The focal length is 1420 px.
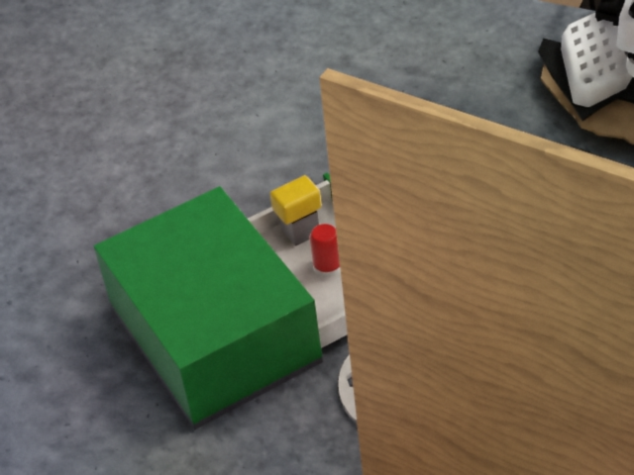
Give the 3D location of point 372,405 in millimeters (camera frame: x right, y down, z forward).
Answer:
(21, 64, 537)

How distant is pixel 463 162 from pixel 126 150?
409 mm

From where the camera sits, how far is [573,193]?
1.313 ft

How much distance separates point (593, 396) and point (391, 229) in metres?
0.085

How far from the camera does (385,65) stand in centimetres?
82.8

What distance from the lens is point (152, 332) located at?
645mm

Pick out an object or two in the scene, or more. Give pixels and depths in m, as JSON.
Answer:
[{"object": "yellow block", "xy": [305, 200], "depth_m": 0.704}]

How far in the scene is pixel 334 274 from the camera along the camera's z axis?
0.705 m

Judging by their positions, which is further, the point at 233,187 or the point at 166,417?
the point at 233,187

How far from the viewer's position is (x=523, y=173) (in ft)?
1.331

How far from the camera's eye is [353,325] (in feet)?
1.662

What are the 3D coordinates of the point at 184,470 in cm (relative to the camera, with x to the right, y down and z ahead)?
(-6.0, 10.6, 64.4)

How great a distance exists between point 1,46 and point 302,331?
0.329m

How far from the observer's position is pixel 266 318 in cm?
64.1

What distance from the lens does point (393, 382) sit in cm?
51.8

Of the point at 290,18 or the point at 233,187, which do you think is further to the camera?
the point at 290,18

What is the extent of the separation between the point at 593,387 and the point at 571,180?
0.291 ft

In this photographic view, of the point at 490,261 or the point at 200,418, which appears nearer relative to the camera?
the point at 490,261
